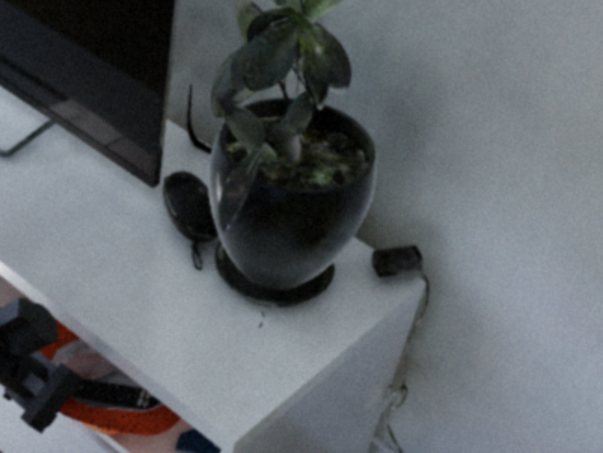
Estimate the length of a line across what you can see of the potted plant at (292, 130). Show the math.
Real size ≈ 20.5 cm
Opposite edges: (220, 130), (366, 130)
Size in the image = 366 − 220 = 146 px
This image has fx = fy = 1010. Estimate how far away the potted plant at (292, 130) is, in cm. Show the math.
Distance = focal length × real size / size in the image = 1010 × 20.5 / 146 = 141.8 cm
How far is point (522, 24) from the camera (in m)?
1.31
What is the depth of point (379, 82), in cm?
151.1
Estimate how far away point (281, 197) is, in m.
1.30
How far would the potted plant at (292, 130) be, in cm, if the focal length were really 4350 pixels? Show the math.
Distance = focal length × real size / size in the image = 4350 × 20.5 / 146 = 610.8 cm
